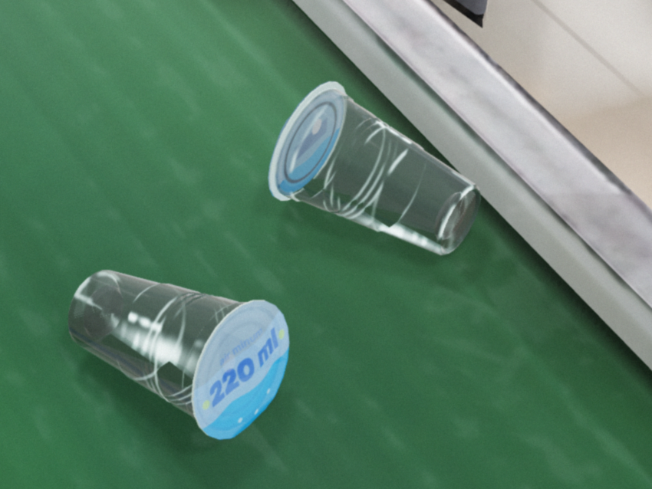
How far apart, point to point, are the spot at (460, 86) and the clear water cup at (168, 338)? 21.8 cm
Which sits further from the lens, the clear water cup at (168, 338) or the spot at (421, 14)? The spot at (421, 14)
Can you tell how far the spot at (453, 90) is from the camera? 105.3 cm
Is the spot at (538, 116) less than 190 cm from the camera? Yep
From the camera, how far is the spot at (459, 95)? 105.0 cm
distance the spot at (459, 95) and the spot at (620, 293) 14.7 cm
